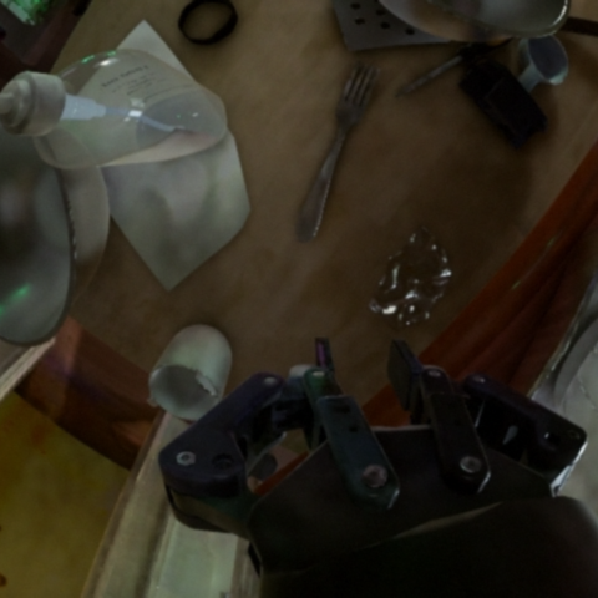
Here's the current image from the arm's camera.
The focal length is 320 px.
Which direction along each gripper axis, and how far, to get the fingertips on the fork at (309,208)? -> 23 millimetres left; 76 millimetres up; 185 millimetres forward.
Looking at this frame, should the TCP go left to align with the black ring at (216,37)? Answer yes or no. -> Yes.
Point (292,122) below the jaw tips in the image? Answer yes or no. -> No.
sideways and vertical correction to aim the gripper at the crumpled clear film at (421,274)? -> 103 millimetres right; 8 millimetres up.
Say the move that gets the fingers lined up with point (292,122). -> 41 millimetres left; 167 millimetres up.
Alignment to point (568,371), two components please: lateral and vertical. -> 203 millimetres right; 43 millimetres down.
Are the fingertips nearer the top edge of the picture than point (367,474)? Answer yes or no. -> Yes.
